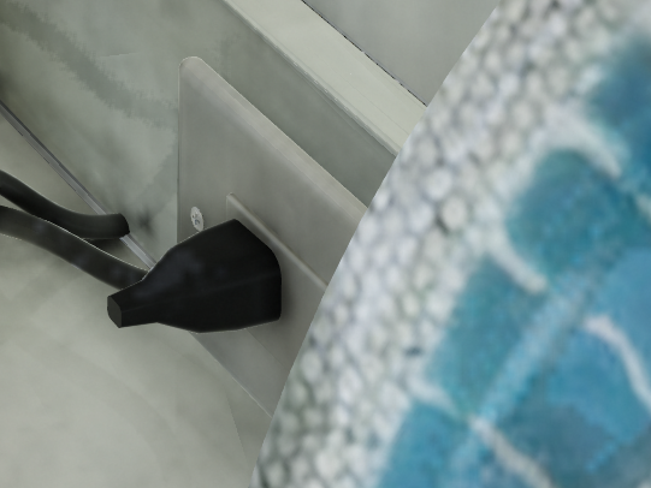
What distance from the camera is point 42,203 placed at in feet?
2.197

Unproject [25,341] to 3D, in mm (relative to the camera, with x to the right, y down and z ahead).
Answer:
(-80, 26, 650)

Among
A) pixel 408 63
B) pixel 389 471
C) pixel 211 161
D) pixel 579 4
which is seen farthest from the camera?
pixel 211 161

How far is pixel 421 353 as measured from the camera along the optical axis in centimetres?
37.9

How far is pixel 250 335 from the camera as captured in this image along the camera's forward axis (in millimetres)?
614

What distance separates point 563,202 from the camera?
0.367 meters

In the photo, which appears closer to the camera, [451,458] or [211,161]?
[451,458]

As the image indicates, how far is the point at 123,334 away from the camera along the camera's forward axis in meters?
0.654

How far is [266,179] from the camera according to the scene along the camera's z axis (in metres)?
0.580

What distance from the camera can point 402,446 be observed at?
38.2 cm

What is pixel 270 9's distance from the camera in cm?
59.0

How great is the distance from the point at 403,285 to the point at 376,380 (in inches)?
0.63

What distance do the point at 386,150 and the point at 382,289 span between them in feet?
0.562

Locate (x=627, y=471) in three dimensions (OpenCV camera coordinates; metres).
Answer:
(0.044, 0.033, 0.357)

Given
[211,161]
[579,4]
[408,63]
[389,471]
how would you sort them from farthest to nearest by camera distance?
[211,161]
[408,63]
[389,471]
[579,4]

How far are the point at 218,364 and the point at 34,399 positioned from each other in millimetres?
50

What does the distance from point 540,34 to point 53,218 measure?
0.328 m

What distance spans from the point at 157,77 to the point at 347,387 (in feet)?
0.872

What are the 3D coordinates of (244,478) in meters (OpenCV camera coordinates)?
(-0.020, 0.059, 0.612)

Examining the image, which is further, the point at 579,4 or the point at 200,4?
the point at 200,4

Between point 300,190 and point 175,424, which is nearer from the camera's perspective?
point 300,190

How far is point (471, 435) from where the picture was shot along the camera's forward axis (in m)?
0.378

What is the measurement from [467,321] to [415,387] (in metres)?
0.014
